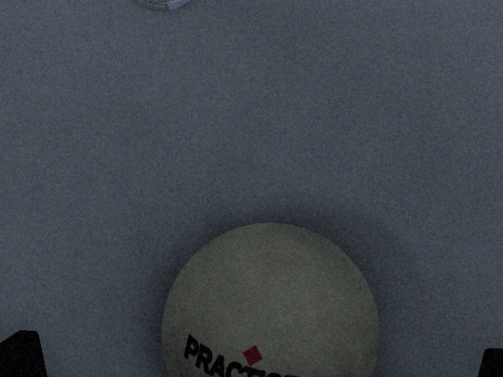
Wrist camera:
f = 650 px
In this image, how far are the gripper's fingertips from the spot at pixel column 114, row 63 (meters)? Round it. Answer in JSON. -> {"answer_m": 0.07}
In this image, how far are the gripper's fingertips from the spot at pixel column 370, row 229 (meters)? Round it. Answer in JSON. -> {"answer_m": 0.05}
In this image, how far are the gripper's fingertips from the spot at pixel column 101, row 90 (meters)? Round it. Answer in JSON. -> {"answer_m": 0.07}
